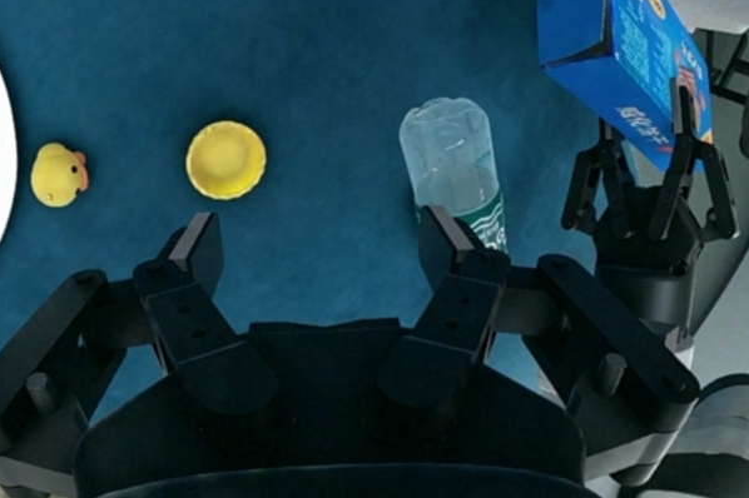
> Still short of the yellow rubber duck after the jaws advance 30 mm straight ahead? Yes or no?
Yes
> what correction lines the end effector up with the blue cookie box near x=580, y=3? horizontal and vertical
(Unit: millimetres) Use signs: + is left and down.
[-141, -95]
> Relative move from jaws to the small yellow cup in millimetres? Use signs: + is left and down and forward.
[50, -1, 122]
> How much more must the gripper move forward for its fingers to be level with the blue cookie box in millimetres?
79
> Which way to the yellow rubber duck from the tool tip, left or right?
left
